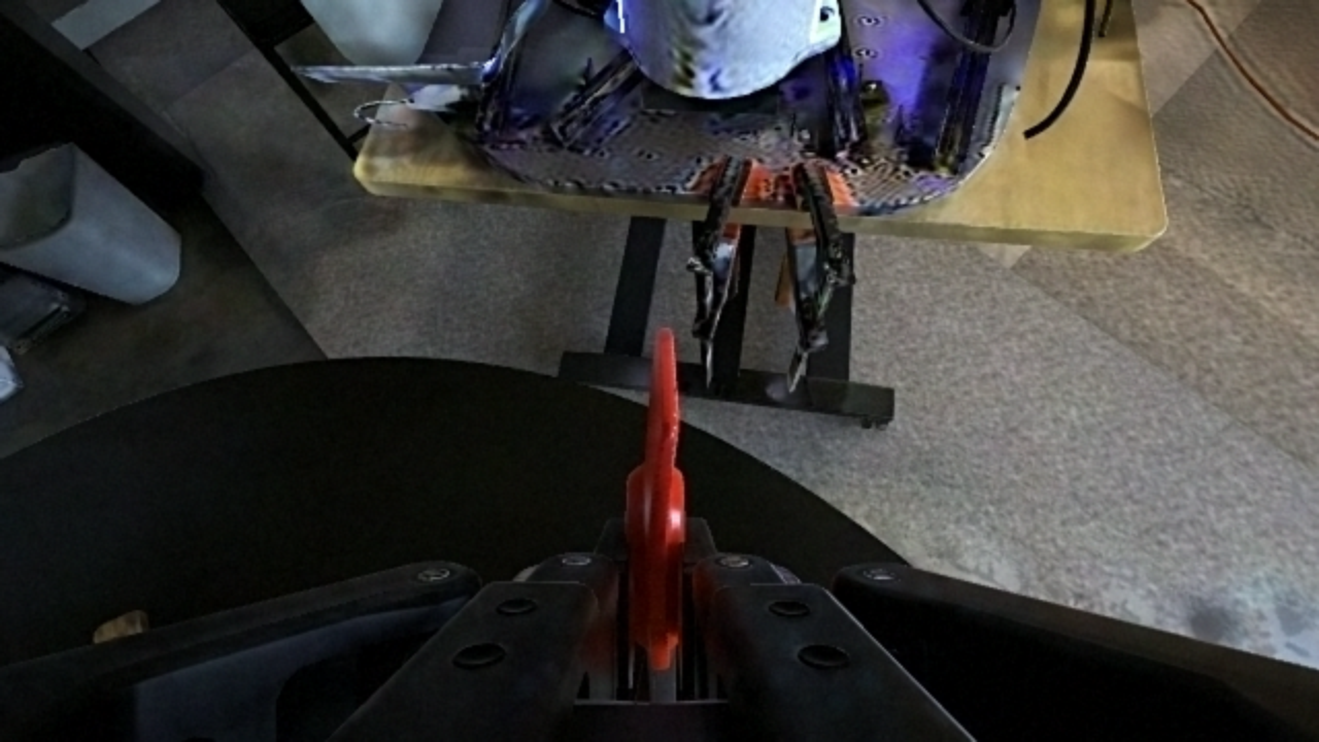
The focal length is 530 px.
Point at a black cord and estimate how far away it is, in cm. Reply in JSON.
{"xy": [1089, 21], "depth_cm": 38.3}
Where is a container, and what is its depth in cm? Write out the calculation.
Pixel: (71, 225)
Opposite edges: (70, 284), (106, 171)
Span in the image = √((106 − 70)² + (284 − 171)²) = 119 px
True span ≈ 27.9 cm
Distance from the camera = focal length × true span / span in the image = 530 × 27.9 / 119 = 124.3 cm
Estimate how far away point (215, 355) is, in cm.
129.1
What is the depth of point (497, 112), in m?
0.43
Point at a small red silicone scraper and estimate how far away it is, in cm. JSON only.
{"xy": [652, 520], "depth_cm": 8.0}
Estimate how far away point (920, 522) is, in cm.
100.3
